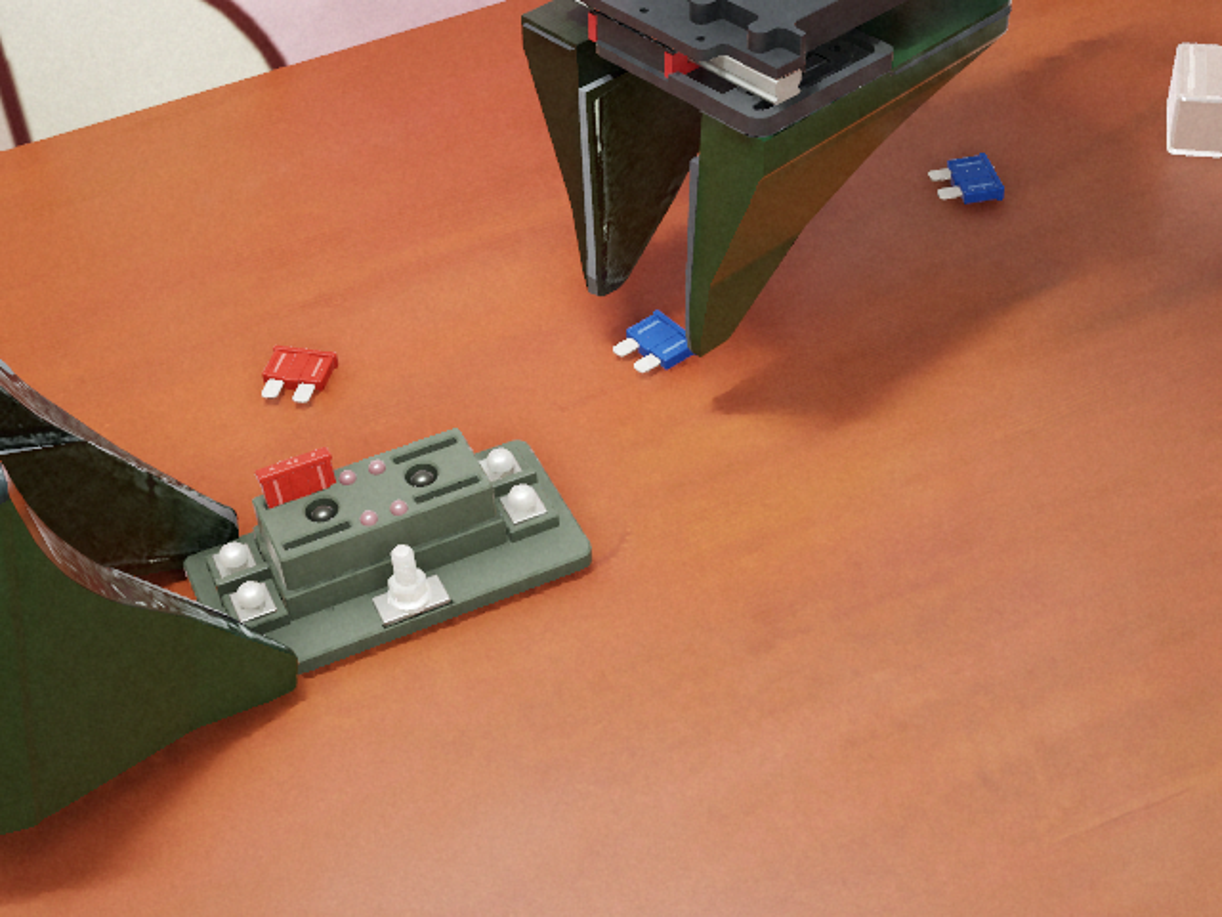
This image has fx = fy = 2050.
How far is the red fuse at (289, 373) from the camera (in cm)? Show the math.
True size: about 1.9 cm
Opposite edges: (263, 370), (328, 378)
Size in pixels = sqrt((328 - 263)^2 + (378 - 370)^2) = 65 px
Depth = focal length * true size / size in pixels = 2050 * 1.9 / 65 = 59.9 cm
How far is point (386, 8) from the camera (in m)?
0.718
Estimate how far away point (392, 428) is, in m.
0.576
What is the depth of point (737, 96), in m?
0.499
